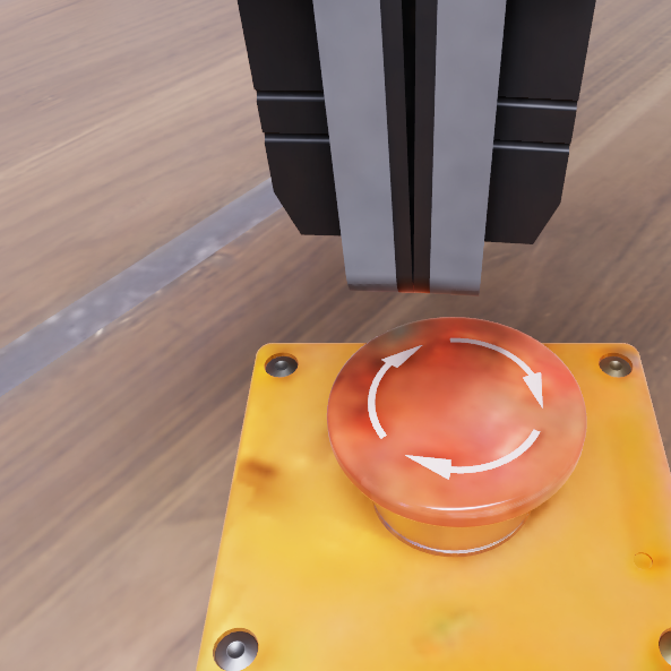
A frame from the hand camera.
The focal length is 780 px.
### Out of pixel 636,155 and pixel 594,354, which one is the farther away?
pixel 636,155

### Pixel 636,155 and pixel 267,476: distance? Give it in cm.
24.4 cm

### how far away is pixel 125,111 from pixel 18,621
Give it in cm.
23.7 cm

